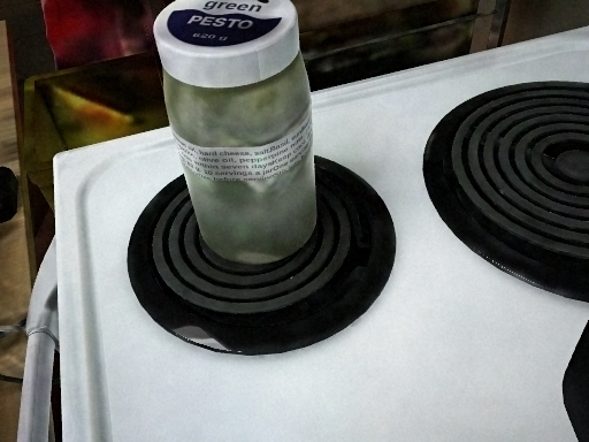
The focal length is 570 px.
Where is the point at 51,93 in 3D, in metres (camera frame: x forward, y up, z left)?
(0.824, 0.185, 0.354)

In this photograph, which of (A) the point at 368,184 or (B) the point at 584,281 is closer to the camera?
(B) the point at 584,281

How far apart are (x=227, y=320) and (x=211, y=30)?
19.5cm

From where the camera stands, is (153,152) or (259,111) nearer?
(259,111)

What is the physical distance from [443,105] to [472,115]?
38mm

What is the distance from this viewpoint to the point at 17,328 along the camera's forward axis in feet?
1.75

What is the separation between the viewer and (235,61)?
270 mm

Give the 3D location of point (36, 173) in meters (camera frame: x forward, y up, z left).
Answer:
(0.669, 0.056, 0.305)

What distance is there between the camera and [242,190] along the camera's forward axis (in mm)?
328

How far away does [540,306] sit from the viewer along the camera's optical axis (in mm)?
362

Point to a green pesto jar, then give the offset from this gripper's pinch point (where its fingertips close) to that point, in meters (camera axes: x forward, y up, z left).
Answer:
(259,149), offset (0.218, 0.047, 0.015)

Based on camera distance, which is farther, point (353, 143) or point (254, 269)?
point (353, 143)

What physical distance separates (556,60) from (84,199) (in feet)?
1.48

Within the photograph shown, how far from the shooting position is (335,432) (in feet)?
1.03

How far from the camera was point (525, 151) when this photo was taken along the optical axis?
445mm

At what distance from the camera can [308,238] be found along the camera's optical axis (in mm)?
393

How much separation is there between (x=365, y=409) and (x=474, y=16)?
0.66 meters

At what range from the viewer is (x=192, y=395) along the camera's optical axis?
1.098ft
